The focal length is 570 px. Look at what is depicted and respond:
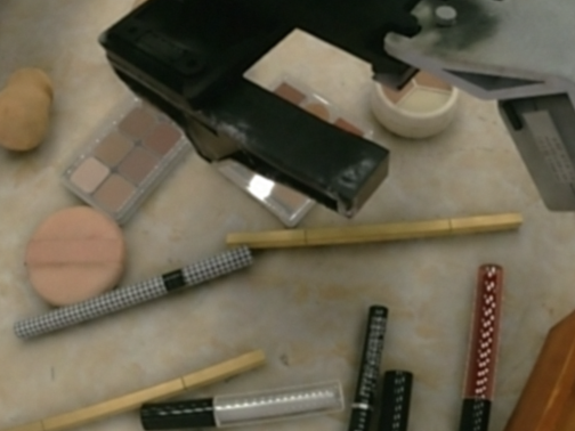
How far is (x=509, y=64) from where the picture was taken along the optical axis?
0.371 ft

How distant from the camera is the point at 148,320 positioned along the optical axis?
0.277 metres

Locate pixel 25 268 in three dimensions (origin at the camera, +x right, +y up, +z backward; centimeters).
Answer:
(-14.4, -3.3, -29.2)

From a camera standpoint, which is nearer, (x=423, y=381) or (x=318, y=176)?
(x=318, y=176)

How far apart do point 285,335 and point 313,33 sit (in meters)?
0.162

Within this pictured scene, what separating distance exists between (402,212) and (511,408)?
4.57 inches

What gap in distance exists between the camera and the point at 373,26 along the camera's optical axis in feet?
0.445

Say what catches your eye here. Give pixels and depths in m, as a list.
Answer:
- gold pencil (390,230): 0.283 m
- pink makeup puff (96,257): 0.281 m
- houndstooth pen (99,305): 0.271 m

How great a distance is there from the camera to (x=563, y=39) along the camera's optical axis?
112mm

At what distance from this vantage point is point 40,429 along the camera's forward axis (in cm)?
24.6

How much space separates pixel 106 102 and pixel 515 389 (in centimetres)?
28.6

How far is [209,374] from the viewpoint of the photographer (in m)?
0.256

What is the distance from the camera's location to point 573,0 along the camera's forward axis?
12.1 centimetres

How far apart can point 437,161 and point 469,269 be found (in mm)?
65

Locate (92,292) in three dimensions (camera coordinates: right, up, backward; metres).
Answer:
(-0.098, -0.041, -0.275)

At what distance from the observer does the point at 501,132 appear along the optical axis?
312mm
